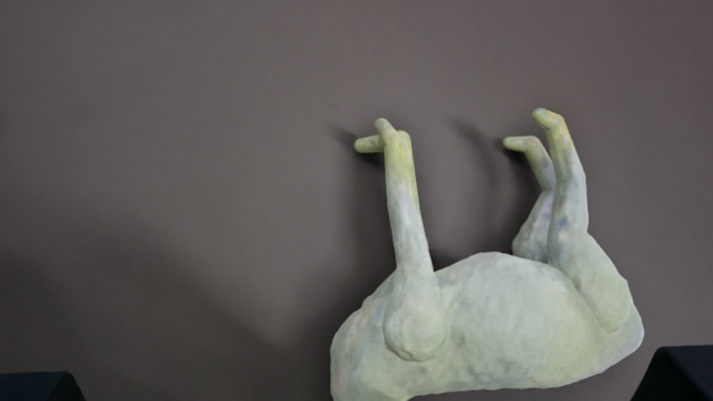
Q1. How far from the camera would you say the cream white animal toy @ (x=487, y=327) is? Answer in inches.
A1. 5.4

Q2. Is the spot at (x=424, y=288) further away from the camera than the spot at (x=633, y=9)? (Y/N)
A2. N.

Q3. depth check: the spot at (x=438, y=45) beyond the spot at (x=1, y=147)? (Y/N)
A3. Y.

